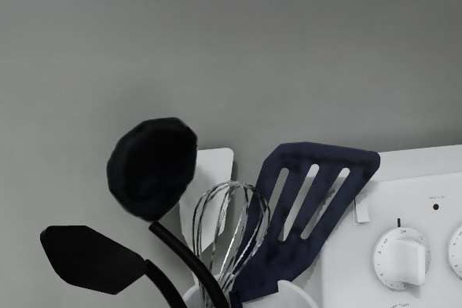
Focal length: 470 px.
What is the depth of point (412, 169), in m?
0.438
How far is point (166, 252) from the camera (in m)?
0.509
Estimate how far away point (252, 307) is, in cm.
43.7
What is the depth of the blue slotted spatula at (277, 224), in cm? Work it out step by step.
Actual size ≈ 16.2 cm
Endpoints: (228, 296), (334, 145)
Size in the image = √((334 − 228)² + (296 − 145)²) = 184 px
Distance from the camera = focal length × actual size ÷ size in the image = 470 × 16.2 ÷ 184 = 41.4 cm
